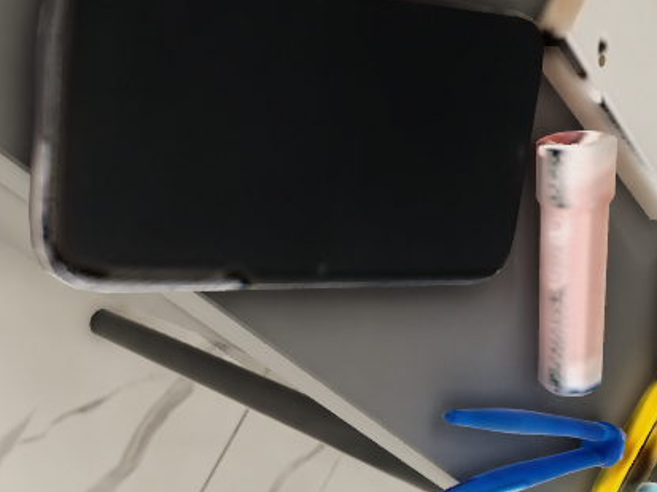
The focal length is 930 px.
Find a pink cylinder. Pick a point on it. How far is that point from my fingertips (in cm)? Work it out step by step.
Where the fingertips would meet: at (243, 364), depth ≈ 7.3 cm
Pink cylinder: at (576, 324), depth ≈ 31.1 cm
Ahead = object depth - fingertip depth = 31.1 - 7.3 = 23.8 cm
Right of the fingertips ≈ 11.9 cm
Down from the fingertips ≈ -0.5 cm
Total distance = sqrt(ahead^2 + right^2 + down^2) = sqrt(23.8^2 + 11.9^2 + (-0.5)^2) = 26.6 cm
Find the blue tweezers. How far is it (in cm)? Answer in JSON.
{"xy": [600, 433], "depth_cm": 35.1}
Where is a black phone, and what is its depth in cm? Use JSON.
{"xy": [336, 102], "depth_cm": 23.8}
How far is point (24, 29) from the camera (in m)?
0.195
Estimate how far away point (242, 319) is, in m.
0.249
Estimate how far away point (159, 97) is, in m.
0.207
